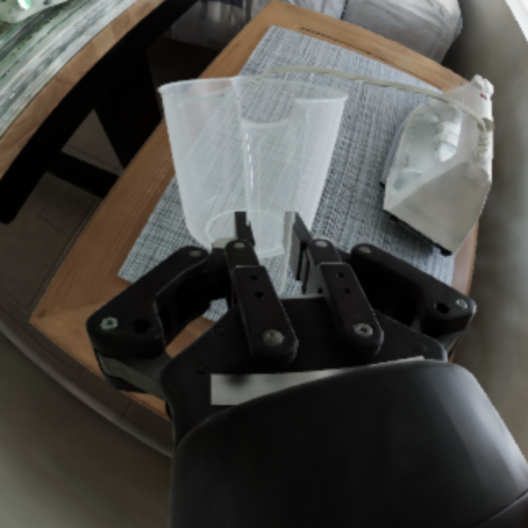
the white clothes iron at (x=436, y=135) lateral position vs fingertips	8.6 inches right
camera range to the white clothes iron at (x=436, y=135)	11.4 inches
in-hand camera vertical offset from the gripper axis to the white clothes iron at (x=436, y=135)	1.8 inches up
